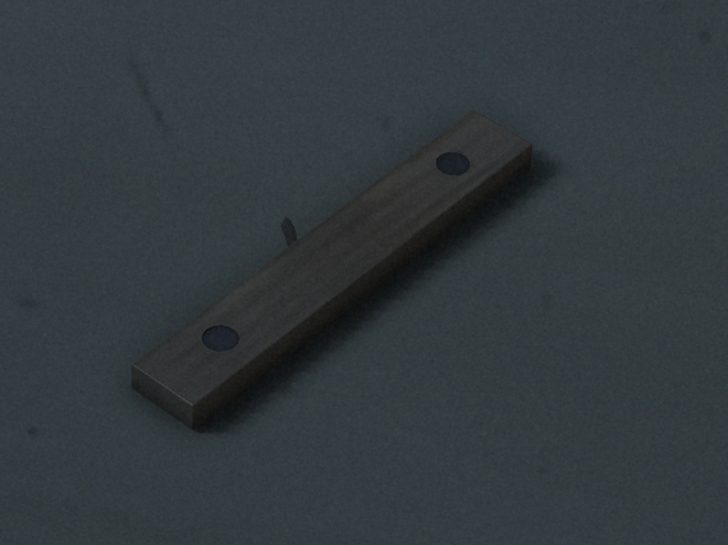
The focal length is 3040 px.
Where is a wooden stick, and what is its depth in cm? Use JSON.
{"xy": [201, 352], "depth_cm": 61.7}
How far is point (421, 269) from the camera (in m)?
0.650
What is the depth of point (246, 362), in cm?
61.6
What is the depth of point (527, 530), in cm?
59.8
